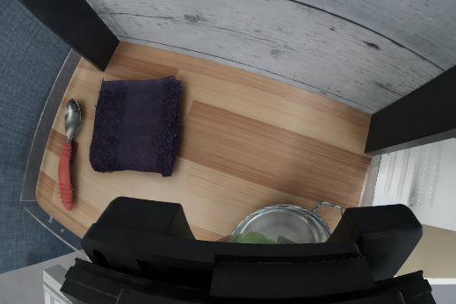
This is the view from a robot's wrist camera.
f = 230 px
- Compute the lateral displacement of the purple cloth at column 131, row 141 from the center of the fingertips.
- 12.7 centimetres left.
- Could you tell me the side and height adjustment to line the gripper up with the spoon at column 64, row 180?
- 21.8 centimetres left and 0.4 centimetres up.
- Along the approach axis only, how far from the fingertips to the purple cloth?
- 8.0 centimetres.
